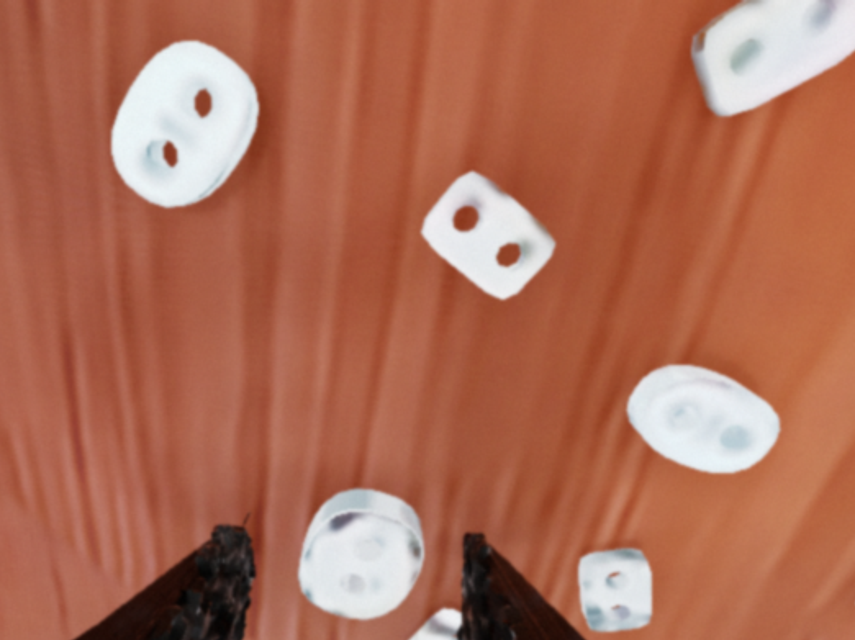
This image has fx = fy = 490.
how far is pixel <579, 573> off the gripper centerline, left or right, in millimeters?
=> 44 mm to the right
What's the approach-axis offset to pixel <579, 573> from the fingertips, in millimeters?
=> about 5 mm
